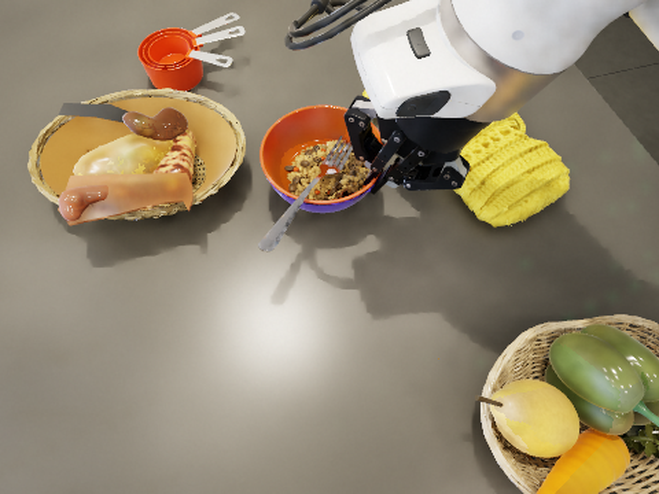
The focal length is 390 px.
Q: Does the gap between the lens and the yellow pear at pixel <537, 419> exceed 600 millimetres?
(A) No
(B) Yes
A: A
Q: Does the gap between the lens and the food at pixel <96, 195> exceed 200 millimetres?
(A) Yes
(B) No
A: A
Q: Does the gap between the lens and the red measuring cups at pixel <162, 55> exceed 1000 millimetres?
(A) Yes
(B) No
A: B
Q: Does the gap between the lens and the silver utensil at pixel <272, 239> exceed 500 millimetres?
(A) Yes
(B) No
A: B
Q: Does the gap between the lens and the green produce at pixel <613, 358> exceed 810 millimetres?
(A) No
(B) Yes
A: A
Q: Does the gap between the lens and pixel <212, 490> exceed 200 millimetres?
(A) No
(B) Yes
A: B
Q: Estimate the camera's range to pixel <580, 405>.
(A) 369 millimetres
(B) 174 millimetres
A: A
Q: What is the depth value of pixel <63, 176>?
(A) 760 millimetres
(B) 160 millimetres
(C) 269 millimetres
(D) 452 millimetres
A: D
